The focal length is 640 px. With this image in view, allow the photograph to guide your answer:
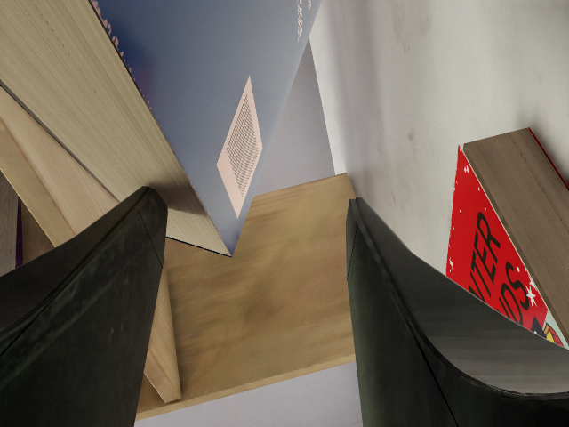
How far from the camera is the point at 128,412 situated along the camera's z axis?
0.121 m

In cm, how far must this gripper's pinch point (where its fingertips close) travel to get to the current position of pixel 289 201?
49.9

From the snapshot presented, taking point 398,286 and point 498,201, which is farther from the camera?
point 498,201

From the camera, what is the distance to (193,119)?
111 mm

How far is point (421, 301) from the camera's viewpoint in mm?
85

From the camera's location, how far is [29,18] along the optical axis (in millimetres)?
74

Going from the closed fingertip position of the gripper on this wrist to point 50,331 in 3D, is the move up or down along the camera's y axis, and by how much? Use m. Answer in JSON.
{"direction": "down", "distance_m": 0.021}

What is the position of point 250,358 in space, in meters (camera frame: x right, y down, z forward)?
(-0.029, 0.121, 0.535)

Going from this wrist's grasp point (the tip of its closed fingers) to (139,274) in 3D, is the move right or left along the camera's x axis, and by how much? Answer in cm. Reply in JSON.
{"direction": "left", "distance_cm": 2.1}

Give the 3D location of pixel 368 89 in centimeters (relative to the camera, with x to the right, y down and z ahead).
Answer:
(5.9, -8.7, 45.2)

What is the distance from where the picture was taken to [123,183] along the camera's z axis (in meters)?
0.142

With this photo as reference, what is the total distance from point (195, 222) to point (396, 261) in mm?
70

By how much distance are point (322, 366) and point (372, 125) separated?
0.664ft

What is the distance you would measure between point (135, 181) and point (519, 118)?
14.3 cm

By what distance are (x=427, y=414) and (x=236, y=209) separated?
108mm

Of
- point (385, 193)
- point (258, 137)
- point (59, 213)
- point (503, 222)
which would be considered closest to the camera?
point (258, 137)

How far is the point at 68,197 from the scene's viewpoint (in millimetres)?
351

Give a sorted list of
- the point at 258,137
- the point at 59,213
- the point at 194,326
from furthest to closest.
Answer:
the point at 194,326, the point at 59,213, the point at 258,137

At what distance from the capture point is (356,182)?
1.997 ft

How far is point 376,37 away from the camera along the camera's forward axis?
39.2 centimetres

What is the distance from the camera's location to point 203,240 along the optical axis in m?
0.178

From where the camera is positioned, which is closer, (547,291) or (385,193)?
(547,291)

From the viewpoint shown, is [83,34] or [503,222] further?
[503,222]

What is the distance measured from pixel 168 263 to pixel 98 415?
51.0cm

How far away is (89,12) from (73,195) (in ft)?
1.012

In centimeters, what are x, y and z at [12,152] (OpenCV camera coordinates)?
(-12.5, -2.8, 29.5)

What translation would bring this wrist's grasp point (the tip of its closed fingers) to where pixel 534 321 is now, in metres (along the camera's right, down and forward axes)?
(0.080, 0.037, 0.049)
